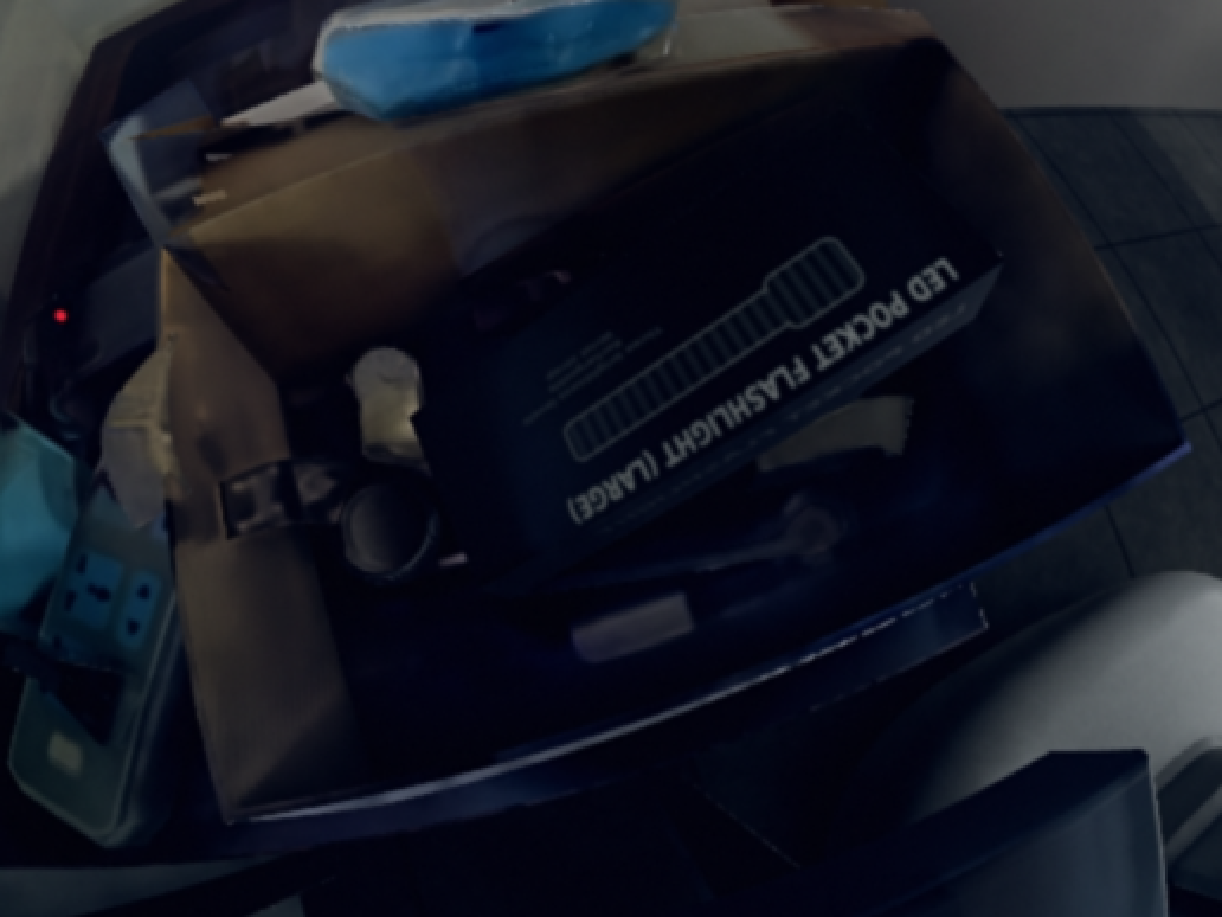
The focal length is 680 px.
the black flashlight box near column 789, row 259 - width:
8.3 centimetres
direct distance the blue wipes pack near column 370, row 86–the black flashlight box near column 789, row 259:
17.1 centimetres
